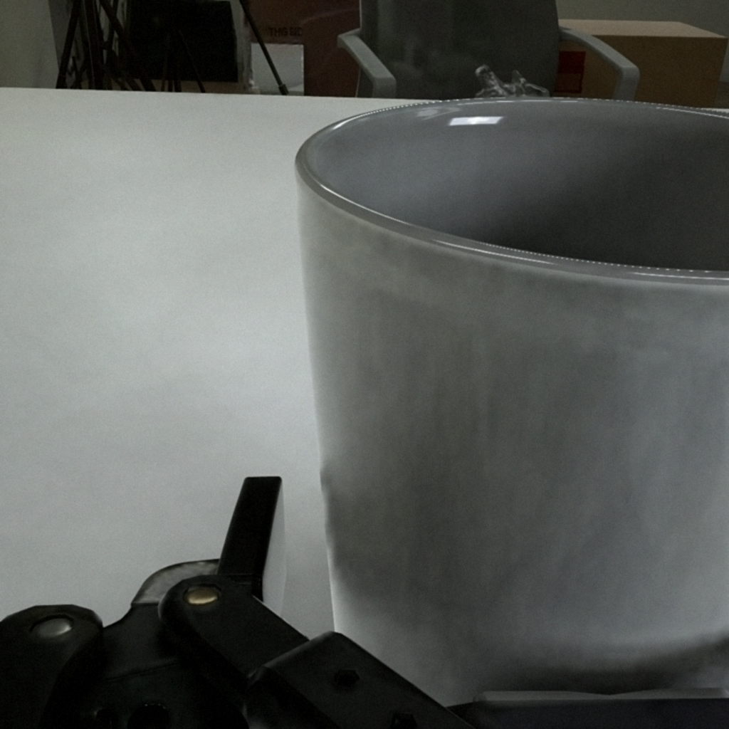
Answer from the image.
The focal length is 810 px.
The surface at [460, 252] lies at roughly 8 cm from the camera.
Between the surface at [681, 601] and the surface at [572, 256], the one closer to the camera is the surface at [681, 601].
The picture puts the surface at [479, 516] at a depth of 9 cm.
